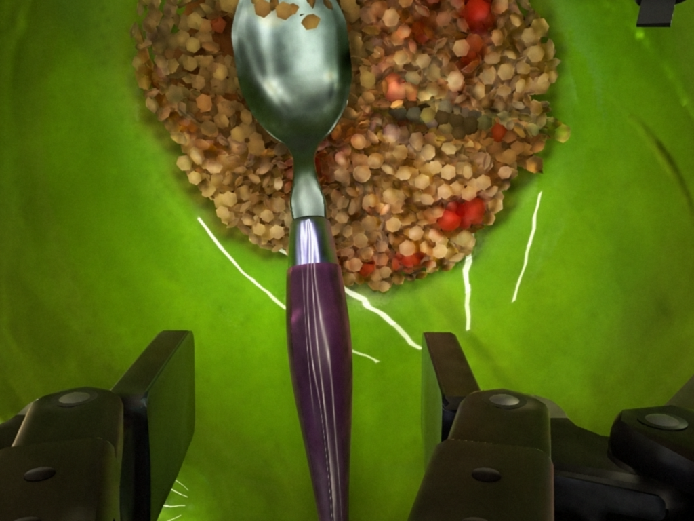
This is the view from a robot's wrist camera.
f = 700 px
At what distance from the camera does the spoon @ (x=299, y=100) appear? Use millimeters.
195 millimeters.

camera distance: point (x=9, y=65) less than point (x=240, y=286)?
Yes.

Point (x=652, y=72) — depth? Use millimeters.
178 millimeters.

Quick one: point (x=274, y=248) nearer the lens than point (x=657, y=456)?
No.

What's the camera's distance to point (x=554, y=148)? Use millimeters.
205 millimeters.

